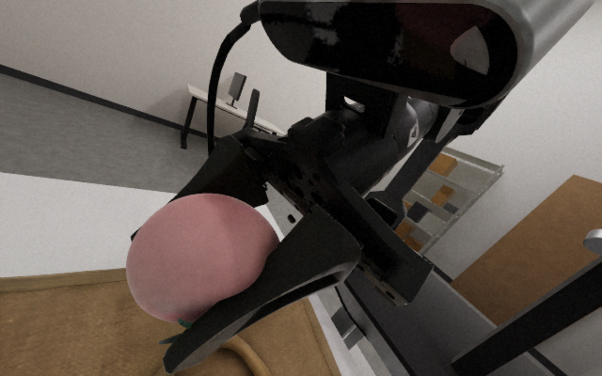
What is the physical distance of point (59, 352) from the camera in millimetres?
159

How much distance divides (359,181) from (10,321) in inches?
12.23

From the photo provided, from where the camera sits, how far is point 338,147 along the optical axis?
0.269 ft

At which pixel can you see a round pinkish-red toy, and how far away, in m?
(166, 283), 0.054 m

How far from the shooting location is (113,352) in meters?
0.176

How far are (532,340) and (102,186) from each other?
825mm

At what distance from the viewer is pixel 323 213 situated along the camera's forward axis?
68mm

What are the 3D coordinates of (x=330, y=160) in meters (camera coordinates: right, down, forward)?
(0.014, -0.013, 0.080)

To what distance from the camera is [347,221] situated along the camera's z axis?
0.288ft

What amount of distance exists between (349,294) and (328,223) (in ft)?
1.336

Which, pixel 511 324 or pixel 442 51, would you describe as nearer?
pixel 442 51

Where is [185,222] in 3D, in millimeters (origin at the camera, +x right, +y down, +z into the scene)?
(-40, 12, 61)

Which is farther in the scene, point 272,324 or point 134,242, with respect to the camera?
point 272,324

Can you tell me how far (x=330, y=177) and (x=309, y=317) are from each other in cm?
32.0

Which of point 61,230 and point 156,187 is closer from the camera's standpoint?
point 61,230

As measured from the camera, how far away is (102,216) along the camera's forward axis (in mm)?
329

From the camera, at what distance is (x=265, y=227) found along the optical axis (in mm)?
78

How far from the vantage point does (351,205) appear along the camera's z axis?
0.078m
